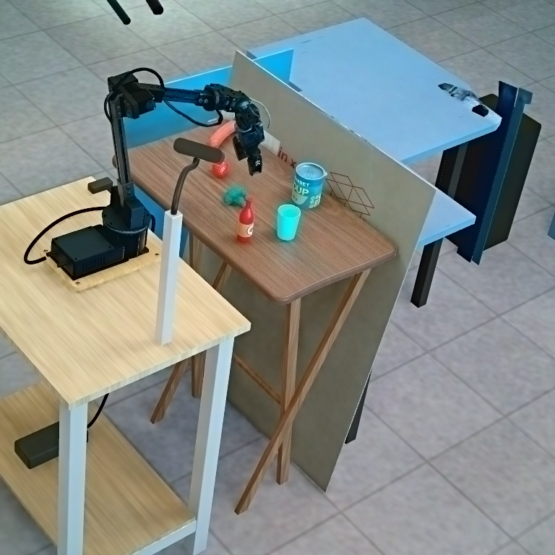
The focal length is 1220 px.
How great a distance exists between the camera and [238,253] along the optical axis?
2578 mm

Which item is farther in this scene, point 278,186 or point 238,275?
point 238,275

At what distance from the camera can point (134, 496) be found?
9.046ft

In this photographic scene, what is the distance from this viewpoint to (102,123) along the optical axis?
4185 mm

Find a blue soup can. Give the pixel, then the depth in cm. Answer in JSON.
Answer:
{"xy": [306, 188], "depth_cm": 270.2}

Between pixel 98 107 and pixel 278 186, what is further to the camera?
pixel 98 107

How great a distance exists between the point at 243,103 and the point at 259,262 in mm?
336

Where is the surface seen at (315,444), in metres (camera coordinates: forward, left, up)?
(3.009, -0.093, -0.411)

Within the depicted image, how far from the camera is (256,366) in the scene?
122.56 inches

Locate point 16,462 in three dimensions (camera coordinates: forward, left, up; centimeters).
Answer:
(279.2, 59.6, -42.1)

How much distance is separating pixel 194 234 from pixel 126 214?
219 millimetres

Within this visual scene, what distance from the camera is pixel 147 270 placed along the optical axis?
8.208 feet

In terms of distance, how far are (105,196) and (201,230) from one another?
235 millimetres

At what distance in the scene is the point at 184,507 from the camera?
274.9 centimetres

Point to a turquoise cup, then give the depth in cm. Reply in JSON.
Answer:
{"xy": [285, 214], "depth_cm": 263.6}

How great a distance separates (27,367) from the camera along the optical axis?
3.231 metres

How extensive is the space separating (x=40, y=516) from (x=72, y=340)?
1.842 ft

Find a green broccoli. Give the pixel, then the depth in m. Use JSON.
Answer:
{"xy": [234, 197], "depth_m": 2.705}

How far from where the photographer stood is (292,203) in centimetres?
274.3

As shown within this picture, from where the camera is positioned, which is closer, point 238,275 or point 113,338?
point 113,338

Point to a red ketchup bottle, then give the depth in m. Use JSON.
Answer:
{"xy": [245, 220], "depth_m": 2.568}
